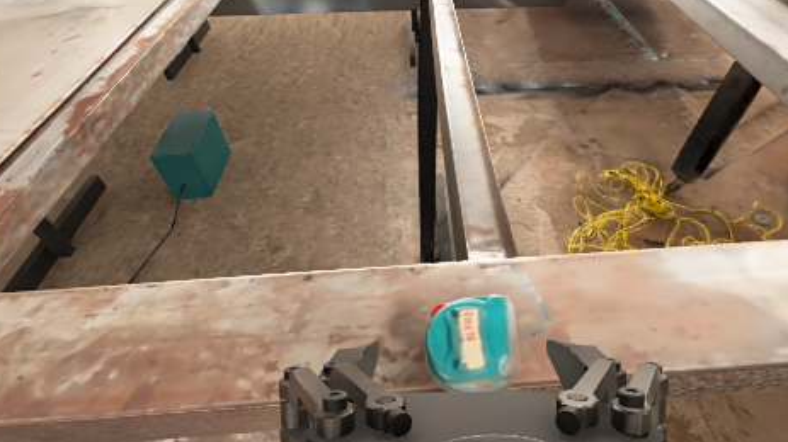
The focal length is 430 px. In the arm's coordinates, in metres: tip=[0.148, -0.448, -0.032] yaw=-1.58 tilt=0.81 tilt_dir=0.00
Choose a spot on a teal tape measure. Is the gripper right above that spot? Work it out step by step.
Teal tape measure: pixel (456, 352)
Where the gripper would land: (461, 364)
Offset right in the image ~ -0.002 m
Offset up in the image ~ 0.007 m
Image right, in the arm's axes = (cos(yaw), sin(yaw)) = (cos(-1.58), sin(-1.58)) = (-0.009, -1.000)
Image up, in the arm's axes = (-sin(yaw), cos(yaw)) = (1.000, -0.009)
Move = offset right * image right + offset up * image up = -0.002 * (-0.009, -1.000) + 0.007 * (1.000, -0.009) = (0.007, 0.002) m
Target = tip + move = (0.148, -0.448) + (0.007, 0.002) = (0.155, -0.446) m
Length of the move = sqrt(0.007**2 + 0.002**2) = 0.007 m
Lined up (within 0.02 m)? 0.007 < 0.02, so yes
